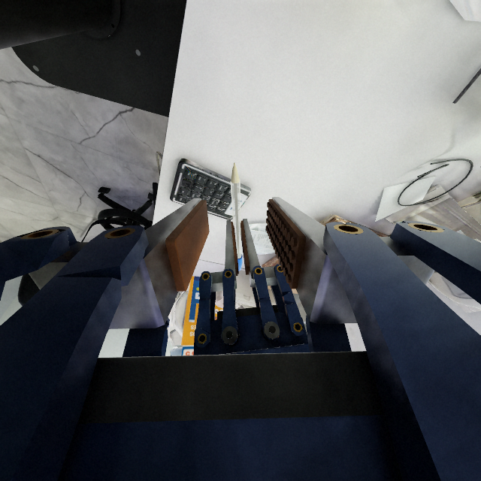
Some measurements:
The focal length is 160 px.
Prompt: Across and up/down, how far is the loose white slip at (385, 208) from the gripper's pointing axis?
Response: 33.4 cm right, 6.8 cm down

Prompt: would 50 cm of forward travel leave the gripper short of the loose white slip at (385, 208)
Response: no

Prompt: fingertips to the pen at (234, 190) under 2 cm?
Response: no

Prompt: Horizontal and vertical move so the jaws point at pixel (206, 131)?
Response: 4.5 cm left, 6.8 cm up

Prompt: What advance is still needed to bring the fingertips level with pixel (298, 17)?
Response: ~14.5 cm

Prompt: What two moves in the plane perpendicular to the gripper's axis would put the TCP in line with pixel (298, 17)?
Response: 6.2 cm right, 15.6 cm up

